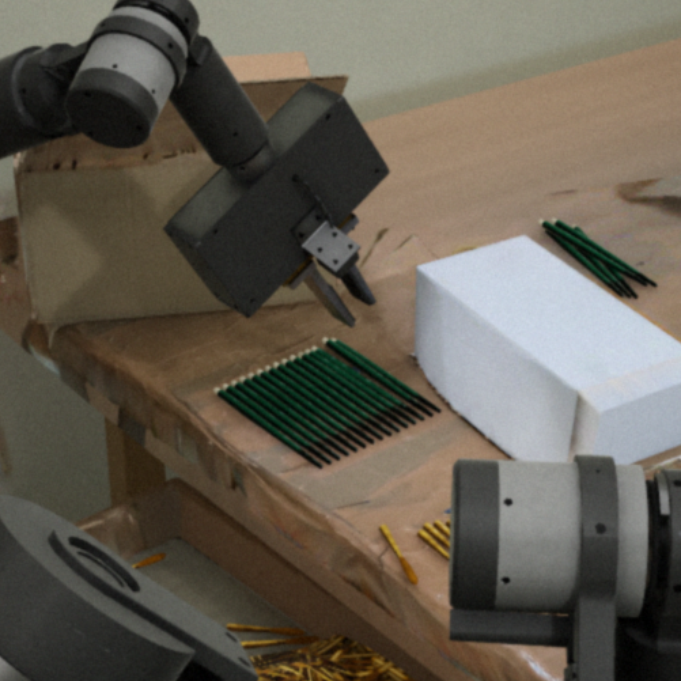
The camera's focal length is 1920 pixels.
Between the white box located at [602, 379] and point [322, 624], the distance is 0.34 m.
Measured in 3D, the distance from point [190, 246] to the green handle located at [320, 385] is 0.23 m.
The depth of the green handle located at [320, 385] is 1.54 m.
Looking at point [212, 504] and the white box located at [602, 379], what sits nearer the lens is the white box located at [602, 379].
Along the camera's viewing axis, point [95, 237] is 1.60 m out.
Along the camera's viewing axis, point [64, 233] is 1.59 m out.
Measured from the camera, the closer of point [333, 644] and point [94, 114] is point [94, 114].
